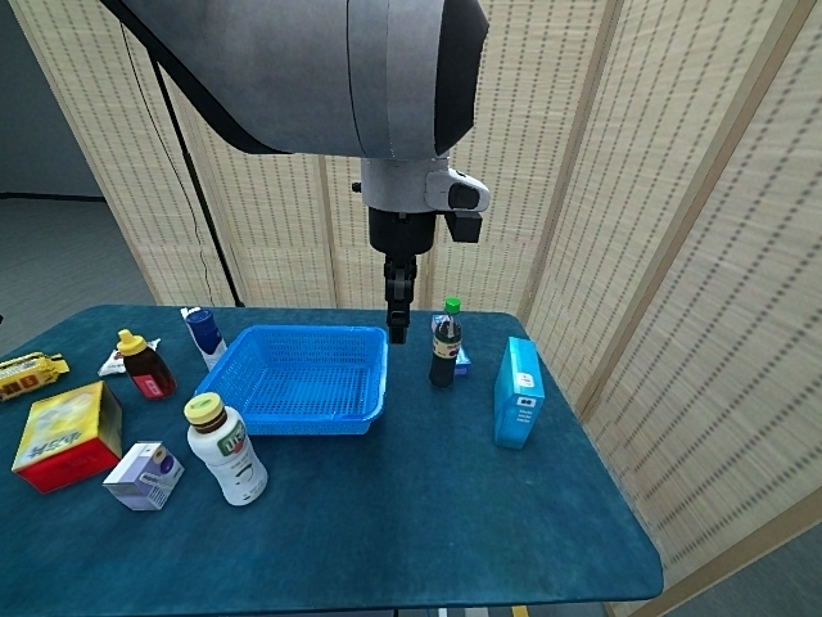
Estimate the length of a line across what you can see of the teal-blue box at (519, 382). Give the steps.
Real size ≈ 22.3 cm
Opposite edges: (519, 338), (519, 449)
Apparent size = 449 − 338 = 111 px
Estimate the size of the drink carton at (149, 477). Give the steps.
Real size ≈ 9.7 cm
Opposite edges: (124, 457), (169, 494)
Apparent size = √((169 − 124)² + (494 − 457)²) = 58 px
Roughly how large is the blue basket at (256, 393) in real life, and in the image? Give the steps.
Real size ≈ 35.5 cm
Opposite edges: (204, 379), (387, 379)
Apparent size = 387 − 204 = 183 px
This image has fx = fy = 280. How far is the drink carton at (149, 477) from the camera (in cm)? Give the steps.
Depth = focal length × real size ÷ apparent size = 280 × 9.7 ÷ 58 = 46.8 cm
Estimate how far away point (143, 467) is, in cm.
42.6
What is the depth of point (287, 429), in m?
0.543
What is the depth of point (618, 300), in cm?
84.3
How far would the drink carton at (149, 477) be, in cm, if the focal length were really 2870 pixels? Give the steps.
Depth = focal length × real size ÷ apparent size = 2870 × 9.7 ÷ 58 = 480.0 cm
